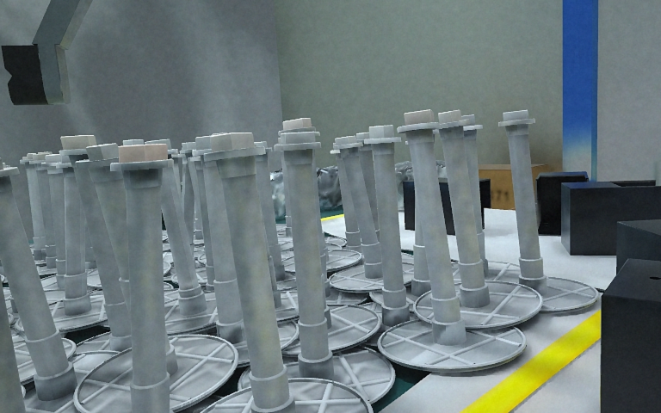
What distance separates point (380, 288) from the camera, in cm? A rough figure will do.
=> 44 cm from the camera.
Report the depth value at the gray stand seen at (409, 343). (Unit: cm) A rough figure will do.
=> Depth: 33 cm.
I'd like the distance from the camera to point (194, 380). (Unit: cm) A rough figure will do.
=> Roughly 29 cm from the viewpoint.
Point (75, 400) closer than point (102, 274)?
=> yes
